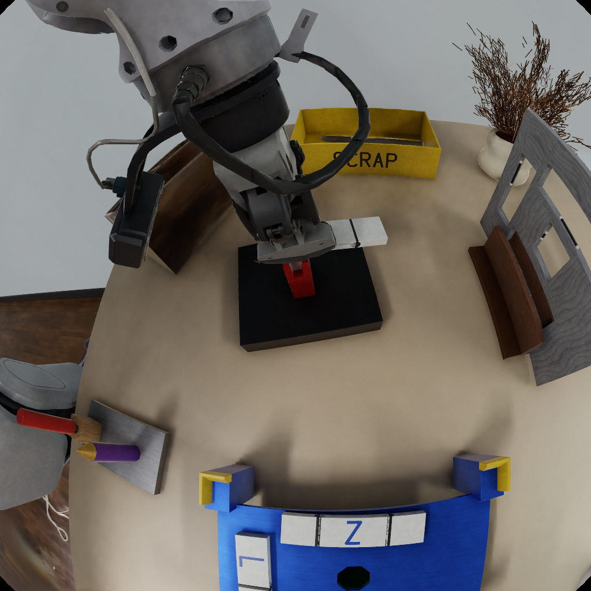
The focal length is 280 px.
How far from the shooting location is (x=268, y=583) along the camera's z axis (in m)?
0.146

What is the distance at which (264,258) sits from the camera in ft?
0.681

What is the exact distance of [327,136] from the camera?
1.530 ft

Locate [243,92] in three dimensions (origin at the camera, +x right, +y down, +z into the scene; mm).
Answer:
(-24, -92, 102)

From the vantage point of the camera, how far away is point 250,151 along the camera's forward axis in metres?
0.129

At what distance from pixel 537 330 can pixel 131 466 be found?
476mm

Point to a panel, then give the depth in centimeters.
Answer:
(567, 287), 17.3 centimeters

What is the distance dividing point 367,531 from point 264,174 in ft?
0.822

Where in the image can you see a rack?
[520, 322]

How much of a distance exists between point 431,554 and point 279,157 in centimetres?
31.3

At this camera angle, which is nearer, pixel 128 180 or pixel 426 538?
pixel 128 180

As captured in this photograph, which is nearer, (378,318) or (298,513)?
(298,513)

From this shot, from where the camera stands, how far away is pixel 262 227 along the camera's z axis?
0.160m

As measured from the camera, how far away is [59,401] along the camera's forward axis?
1.138ft

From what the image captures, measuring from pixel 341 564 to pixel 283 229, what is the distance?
26.6cm

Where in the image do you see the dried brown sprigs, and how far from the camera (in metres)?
(495, 143), 0.321 metres

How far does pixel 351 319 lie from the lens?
280mm

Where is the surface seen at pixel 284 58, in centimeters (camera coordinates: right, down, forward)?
(-0.6, -14.3, 12.7)

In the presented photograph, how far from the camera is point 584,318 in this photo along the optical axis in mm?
150

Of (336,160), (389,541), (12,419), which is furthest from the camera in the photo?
(12,419)
